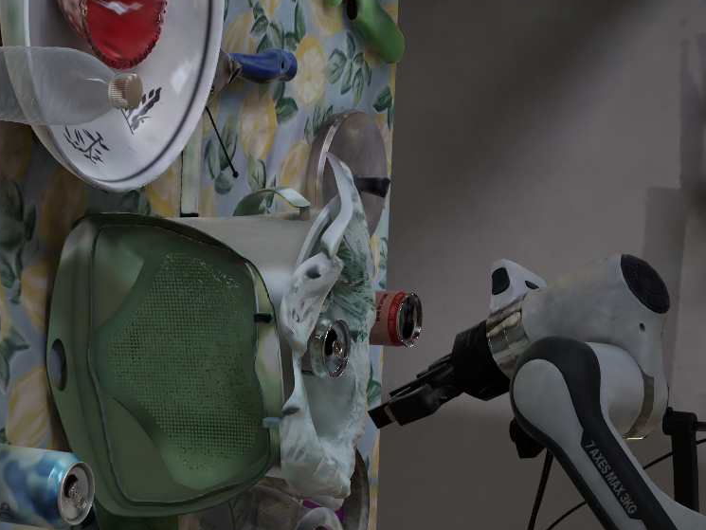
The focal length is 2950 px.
measured depth of the water bottle near (55, 81)	2.35 metres
the drink can near (34, 489) z distance from camera	2.46 metres
lens-to-pale green bag near (316, 413) distance	2.77 metres
the green lighter near (374, 34) z distance from camera	3.13 metres
distance from camera to point (690, 447)	3.25 metres
point (216, 319) z distance from camera	2.60 metres
measured distance the green lighter near (374, 34) to the drink can near (34, 489)	0.84 metres
distance camera to point (304, 78)	3.03 metres
